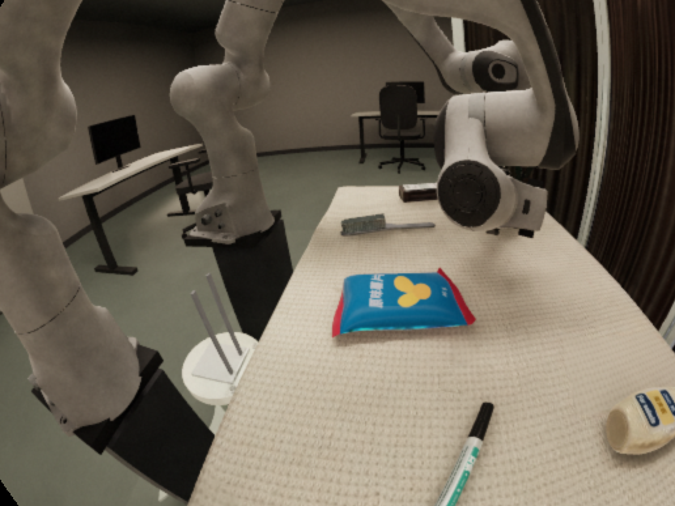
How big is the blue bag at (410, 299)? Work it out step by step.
True span ≈ 17.6 cm
Edge pixels: (337, 306), (461, 295)
Apparent span = √((461 - 337)² + (306 - 295)²) = 124 px
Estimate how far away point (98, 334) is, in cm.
23.6
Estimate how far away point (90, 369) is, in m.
0.210
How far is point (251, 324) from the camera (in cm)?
76.4
